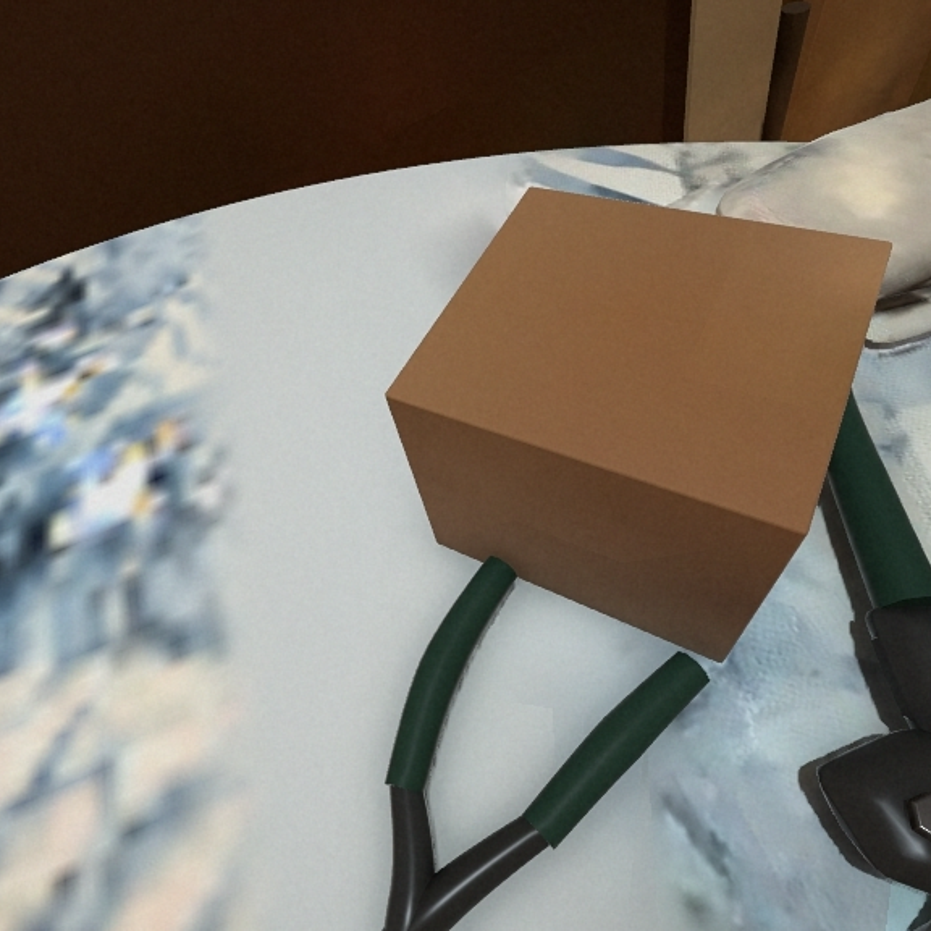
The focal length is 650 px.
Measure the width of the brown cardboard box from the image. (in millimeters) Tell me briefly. About 91 mm.
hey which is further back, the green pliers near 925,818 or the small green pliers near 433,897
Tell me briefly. The more distant is the small green pliers.
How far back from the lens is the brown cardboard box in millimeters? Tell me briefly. The depth is 142 mm.
